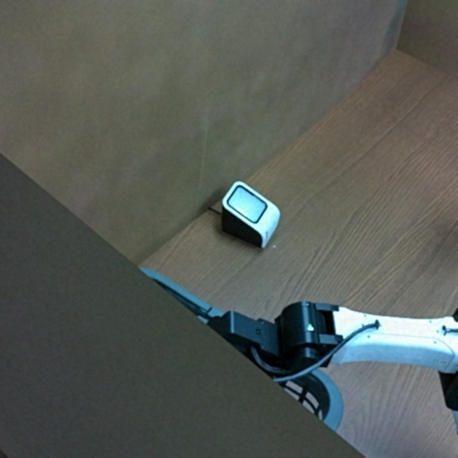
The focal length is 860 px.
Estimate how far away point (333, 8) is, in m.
1.883
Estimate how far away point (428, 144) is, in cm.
211.8
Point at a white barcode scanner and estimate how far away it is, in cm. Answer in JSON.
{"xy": [252, 227], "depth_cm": 178.5}
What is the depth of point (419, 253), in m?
1.871
